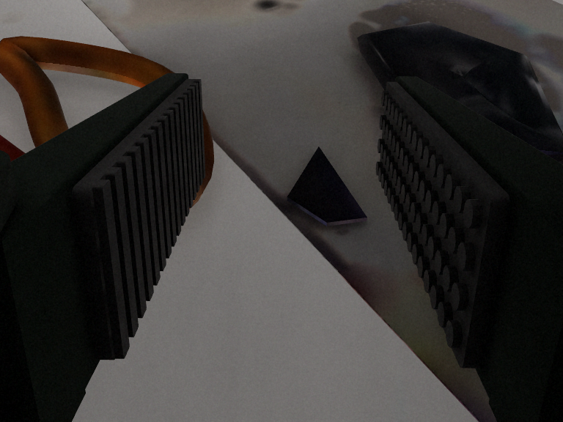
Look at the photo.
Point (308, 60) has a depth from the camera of 21.3 centimetres.
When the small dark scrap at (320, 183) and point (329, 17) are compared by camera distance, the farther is point (329, 17).
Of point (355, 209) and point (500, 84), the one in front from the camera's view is point (355, 209).
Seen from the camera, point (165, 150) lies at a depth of 8.5 centimetres.
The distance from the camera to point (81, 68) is 19.6 centimetres.
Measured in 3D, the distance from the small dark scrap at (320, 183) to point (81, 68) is 10.0 centimetres.
